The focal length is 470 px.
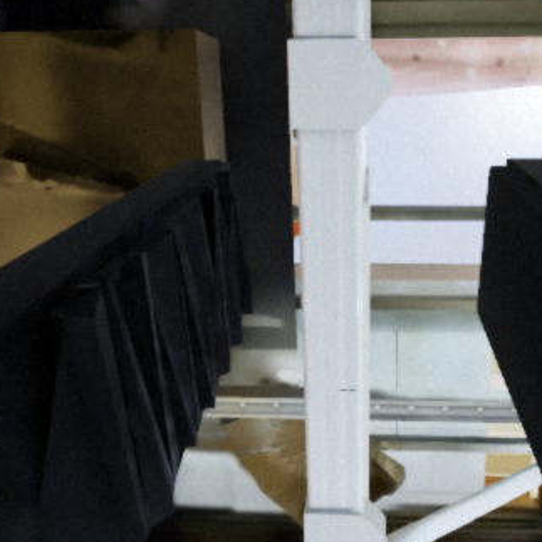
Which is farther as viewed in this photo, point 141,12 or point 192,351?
point 141,12

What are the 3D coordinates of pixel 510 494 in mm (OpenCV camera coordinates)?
(331, 299, 636)

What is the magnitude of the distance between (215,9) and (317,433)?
2.570 feet

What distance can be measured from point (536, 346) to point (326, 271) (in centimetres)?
31.3

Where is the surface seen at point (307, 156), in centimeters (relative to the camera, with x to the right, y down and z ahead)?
(3.0, -8.5, 33.7)

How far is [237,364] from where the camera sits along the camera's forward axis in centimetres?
110.1

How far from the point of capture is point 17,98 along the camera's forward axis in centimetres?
77.7

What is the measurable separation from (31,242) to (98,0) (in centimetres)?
51.2

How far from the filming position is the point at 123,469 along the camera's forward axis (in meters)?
0.047

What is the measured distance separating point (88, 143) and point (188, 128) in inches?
6.38

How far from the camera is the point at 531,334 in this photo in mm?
53

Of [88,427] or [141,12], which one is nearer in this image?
[88,427]

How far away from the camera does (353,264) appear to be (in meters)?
0.357

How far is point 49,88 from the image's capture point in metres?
0.762

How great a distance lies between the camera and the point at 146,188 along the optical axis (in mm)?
66

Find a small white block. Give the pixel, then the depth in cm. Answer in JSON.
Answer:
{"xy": [326, 99], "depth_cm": 31.7}

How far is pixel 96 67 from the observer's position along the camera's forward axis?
0.736m
